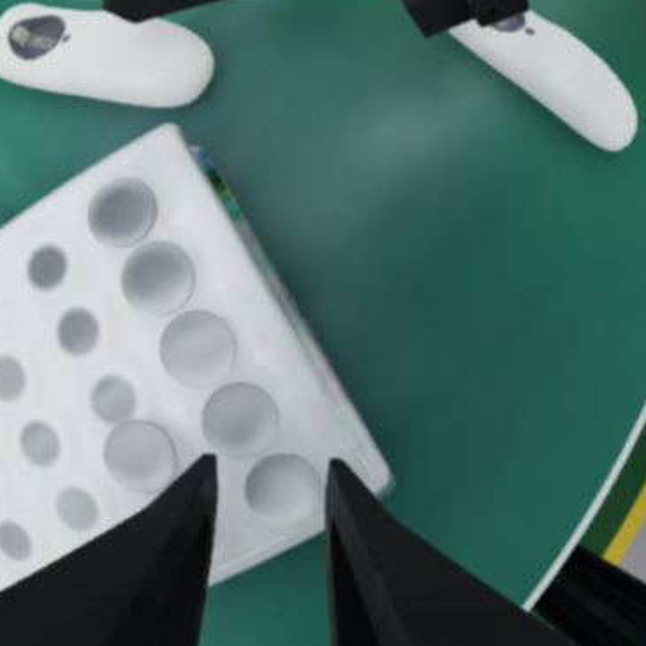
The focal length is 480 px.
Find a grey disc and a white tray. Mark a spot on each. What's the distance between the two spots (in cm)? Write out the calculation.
Grey disc: at (198, 347), depth ≈ 12.0 cm
White tray: at (44, 326), depth ≈ 12.2 cm
Difference across the image ≈ 4.5 cm
Depth difference = 12.2 - 12.0 = 0.2 cm
Straight-line distance = sqrt(difference across the image^2 + depth difference^2) = sqrt(4.5^2 + 0.2^2) = 4.5 cm
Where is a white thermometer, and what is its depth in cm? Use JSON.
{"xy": [562, 62], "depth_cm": 14.0}
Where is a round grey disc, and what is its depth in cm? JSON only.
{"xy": [148, 463], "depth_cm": 11.8}
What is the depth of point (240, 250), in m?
0.124
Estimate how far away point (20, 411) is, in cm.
12.0
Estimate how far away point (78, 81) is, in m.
0.145
